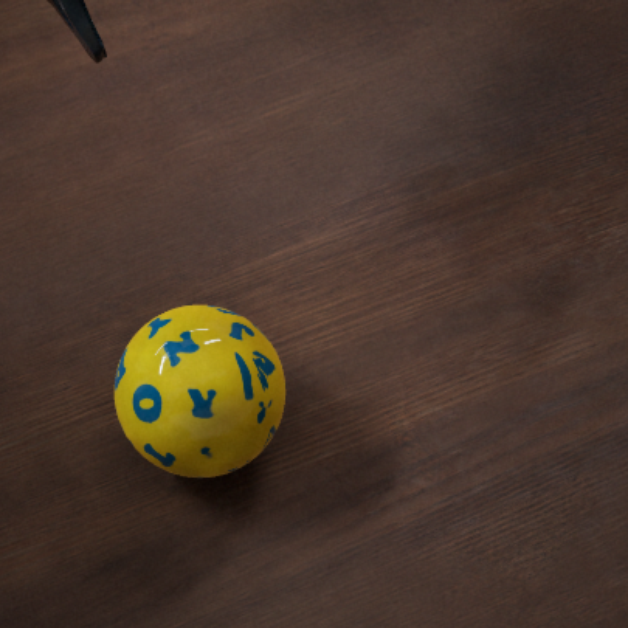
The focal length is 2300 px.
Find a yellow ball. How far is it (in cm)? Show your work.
Position in the image: (205, 357)
Edges: (200, 305), (200, 477)
Size in pixels = 477 - 305 = 172 px
Physical size: about 6.4 cm
Distance = focal length * physical size / size in pixels = 2300 * 6.4 / 172 = 85.6 cm
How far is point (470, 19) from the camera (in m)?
1.004
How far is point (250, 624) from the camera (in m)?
0.862
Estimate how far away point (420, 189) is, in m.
0.959
